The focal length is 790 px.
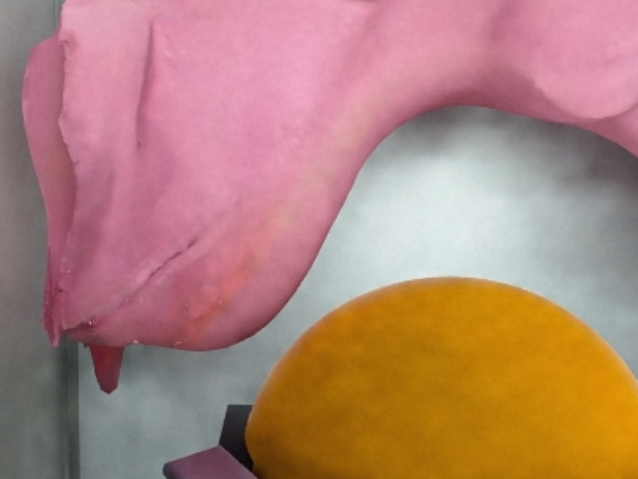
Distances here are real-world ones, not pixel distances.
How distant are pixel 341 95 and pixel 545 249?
0.078 metres

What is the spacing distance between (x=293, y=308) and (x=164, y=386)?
0.041 m

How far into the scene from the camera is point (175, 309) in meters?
0.147

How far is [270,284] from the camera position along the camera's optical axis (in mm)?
147

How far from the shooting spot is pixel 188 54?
16.0cm

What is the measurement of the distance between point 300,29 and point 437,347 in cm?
7.7

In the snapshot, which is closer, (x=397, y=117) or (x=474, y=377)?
(x=474, y=377)

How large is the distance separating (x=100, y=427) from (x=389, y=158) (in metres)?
0.107

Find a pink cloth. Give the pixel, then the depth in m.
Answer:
[174,142], 0.150 m

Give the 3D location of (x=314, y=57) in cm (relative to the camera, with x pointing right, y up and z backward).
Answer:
(-0.1, 3.7, -16.1)

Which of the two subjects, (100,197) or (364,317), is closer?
(364,317)

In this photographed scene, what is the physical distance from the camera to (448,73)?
0.523ft

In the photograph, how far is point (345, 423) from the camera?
0.393 feet

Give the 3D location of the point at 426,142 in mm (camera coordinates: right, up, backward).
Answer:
(26, 24, -197)

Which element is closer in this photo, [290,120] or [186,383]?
[290,120]

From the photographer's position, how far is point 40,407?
0.635ft

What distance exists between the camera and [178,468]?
10.9 cm

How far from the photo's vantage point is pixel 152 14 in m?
0.163
